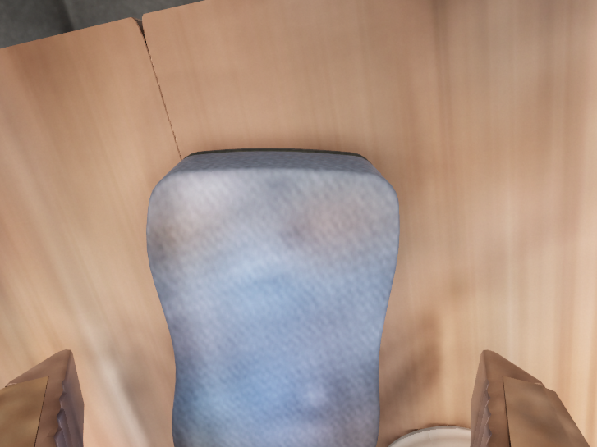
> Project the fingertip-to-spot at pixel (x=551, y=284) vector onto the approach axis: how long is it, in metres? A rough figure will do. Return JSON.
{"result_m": 0.04}
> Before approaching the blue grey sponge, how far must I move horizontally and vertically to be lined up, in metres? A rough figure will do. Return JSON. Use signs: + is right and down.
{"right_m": 0.00, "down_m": -0.04}
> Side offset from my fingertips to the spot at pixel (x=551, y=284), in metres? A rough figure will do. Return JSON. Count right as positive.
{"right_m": 0.11}
